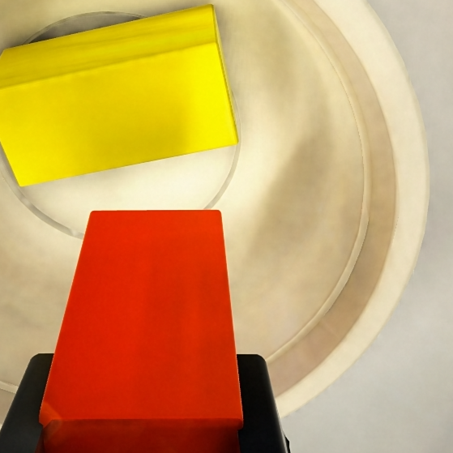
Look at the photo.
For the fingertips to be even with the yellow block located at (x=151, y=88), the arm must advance 6.0 centimetres.
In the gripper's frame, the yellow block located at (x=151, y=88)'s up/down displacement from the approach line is 4.8 centimetres up.
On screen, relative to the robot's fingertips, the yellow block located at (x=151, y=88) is higher.
